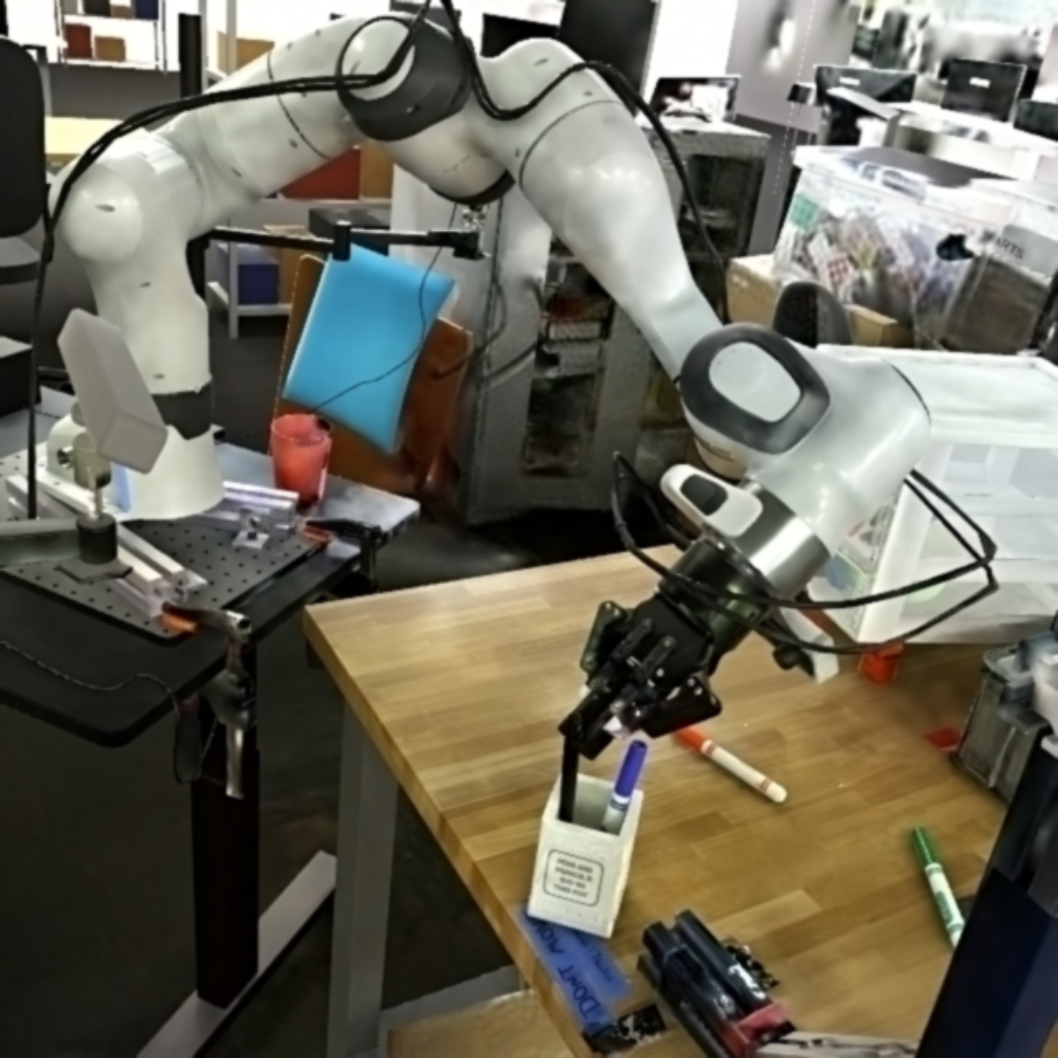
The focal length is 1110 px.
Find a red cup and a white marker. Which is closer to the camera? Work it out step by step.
Red cup: at (308, 471), depth ~ 142.3 cm
White marker: at (938, 880), depth ~ 94.4 cm
Depths: 94.4 < 142.3
Answer: white marker
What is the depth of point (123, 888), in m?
1.826
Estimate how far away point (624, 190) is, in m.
0.880
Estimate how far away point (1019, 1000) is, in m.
0.536
